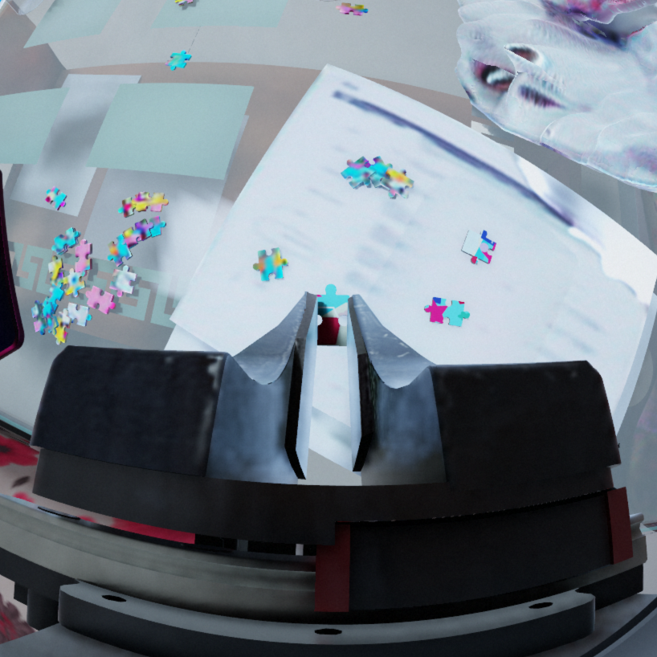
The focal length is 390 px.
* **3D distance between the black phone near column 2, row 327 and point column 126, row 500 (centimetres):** 30
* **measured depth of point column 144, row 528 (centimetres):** 34
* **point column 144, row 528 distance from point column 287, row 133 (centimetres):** 39
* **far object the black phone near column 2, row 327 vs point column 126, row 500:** black phone near column 2, row 327
